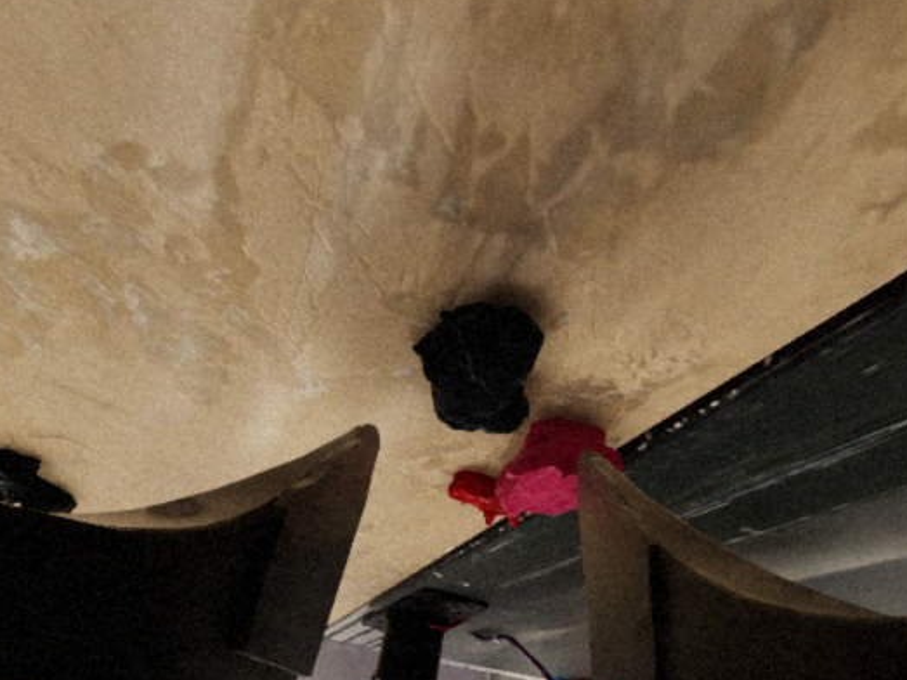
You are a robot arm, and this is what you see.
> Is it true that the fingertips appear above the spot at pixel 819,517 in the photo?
Yes.
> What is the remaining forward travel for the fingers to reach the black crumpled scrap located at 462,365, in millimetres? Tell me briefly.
21 mm.
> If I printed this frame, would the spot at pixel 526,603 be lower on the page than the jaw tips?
Yes.
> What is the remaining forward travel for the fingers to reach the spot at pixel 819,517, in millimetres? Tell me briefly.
33 mm.
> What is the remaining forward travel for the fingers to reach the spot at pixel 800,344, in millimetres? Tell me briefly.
39 mm.
